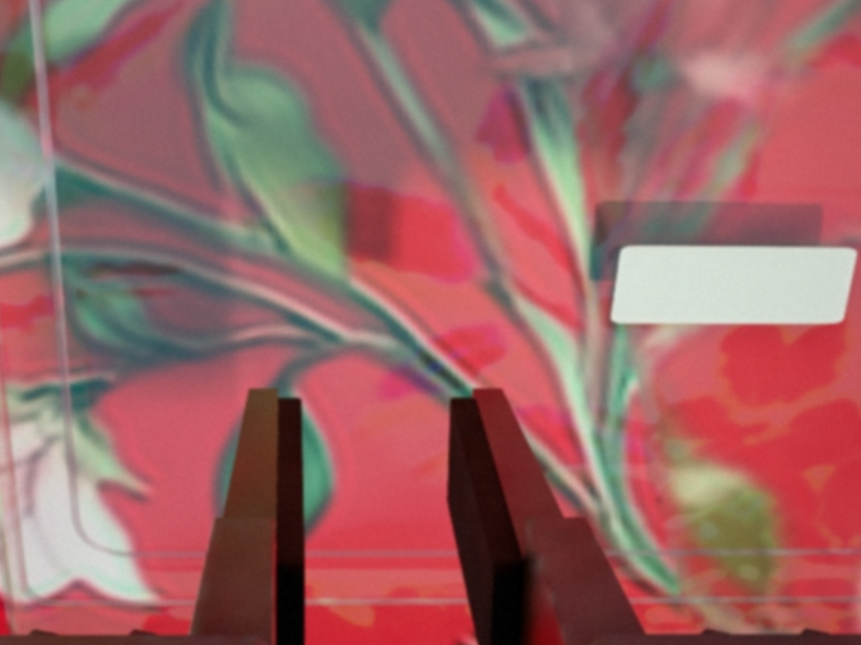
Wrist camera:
**Could you tell me the side and height adjustment to line the gripper up with point (636, 251) (cm)?**
right 4.1 and up 1.4

**Could you tell me the side and height adjustment to line the gripper up with point (758, 319) (cm)?**
right 6.1 and up 0.2

**Could you tell me the side and height adjustment to line the gripper up with point (843, 268) (cm)?**
right 7.3 and up 1.1

**How deep is point (758, 319) relative to the fingertips, in the gripper's pointing direction (cm)? Number only.**
4.4

**If the gripper moves 3 centimeters in the direction it points, is it still short of point (636, 251), or not? Return a boolean.**
True

**how far forward must the claw go to be level with point (843, 268)
Measure in cm. Number only.**
4.2

